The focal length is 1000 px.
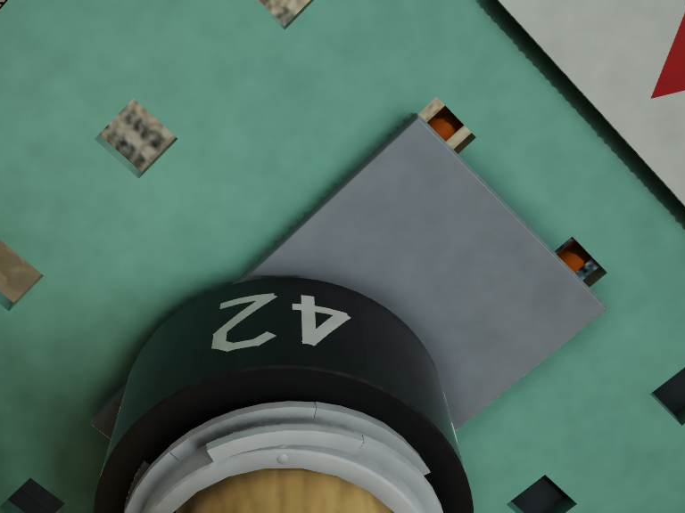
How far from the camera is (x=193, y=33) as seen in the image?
5.32 inches

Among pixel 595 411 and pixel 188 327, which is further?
pixel 595 411

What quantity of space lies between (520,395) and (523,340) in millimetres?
12

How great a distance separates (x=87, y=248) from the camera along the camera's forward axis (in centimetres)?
14.7

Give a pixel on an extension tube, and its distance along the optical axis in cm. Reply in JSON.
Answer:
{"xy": [284, 411], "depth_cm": 12.0}

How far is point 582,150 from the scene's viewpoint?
0.474 ft

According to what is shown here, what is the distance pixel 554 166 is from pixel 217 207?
0.049m

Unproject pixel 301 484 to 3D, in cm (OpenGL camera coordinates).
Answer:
(-0.5, -2.6, -11.4)

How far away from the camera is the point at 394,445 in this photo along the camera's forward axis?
0.410ft

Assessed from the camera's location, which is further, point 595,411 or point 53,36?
point 595,411

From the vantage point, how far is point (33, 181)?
5.60 inches

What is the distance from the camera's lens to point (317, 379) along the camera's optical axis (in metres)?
0.122

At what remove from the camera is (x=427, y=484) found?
0.402ft

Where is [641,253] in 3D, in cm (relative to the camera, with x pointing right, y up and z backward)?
(4.5, 0.0, -15.1)

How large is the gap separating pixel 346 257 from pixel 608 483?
0.061 m

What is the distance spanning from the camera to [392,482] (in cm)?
11.9

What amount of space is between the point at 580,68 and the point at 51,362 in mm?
90
